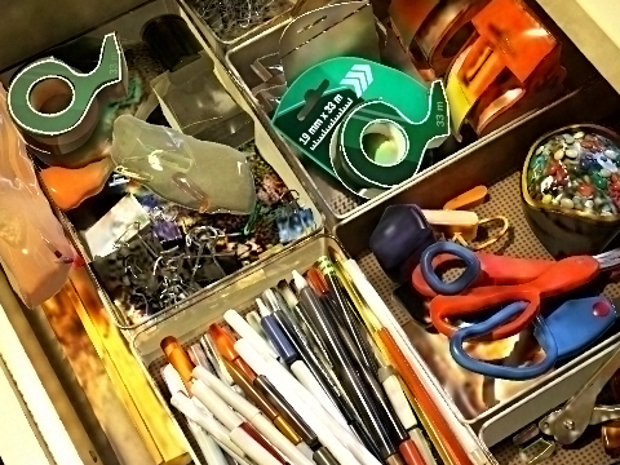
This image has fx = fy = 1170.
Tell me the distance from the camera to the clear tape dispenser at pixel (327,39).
77.8 centimetres or so.
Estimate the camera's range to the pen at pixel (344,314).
The pen at pixel (344,314) sits about 72.1 centimetres away.
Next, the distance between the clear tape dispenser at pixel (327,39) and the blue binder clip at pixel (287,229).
Roughly 12.9 centimetres.
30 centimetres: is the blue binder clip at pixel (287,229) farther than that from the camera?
yes
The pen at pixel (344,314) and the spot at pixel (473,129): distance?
The distance is about 18.2 centimetres.
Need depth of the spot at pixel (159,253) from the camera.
It's roughly 77.2 centimetres from the lens.
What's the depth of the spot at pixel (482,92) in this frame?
Roughly 76.0 centimetres from the viewpoint.
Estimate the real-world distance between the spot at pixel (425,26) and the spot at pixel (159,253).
It's about 24.0 centimetres.
